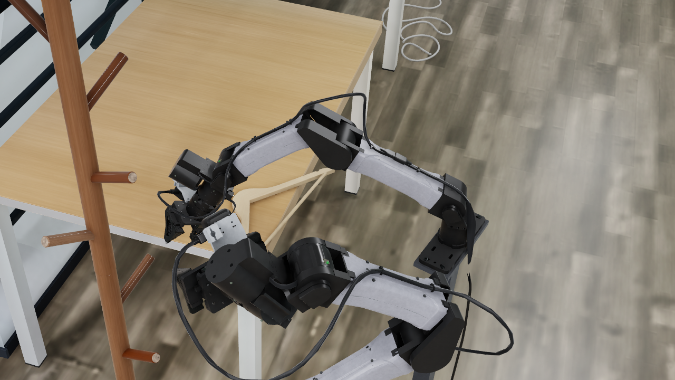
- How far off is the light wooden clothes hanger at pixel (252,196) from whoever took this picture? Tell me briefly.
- Somewhere near 218 centimetres.
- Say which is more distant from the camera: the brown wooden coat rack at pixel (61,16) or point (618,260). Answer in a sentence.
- It would be point (618,260).
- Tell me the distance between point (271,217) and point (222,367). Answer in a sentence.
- I get 77 centimetres.
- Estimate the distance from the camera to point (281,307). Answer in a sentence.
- The depth is 112 centimetres.
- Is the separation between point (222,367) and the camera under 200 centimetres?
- no
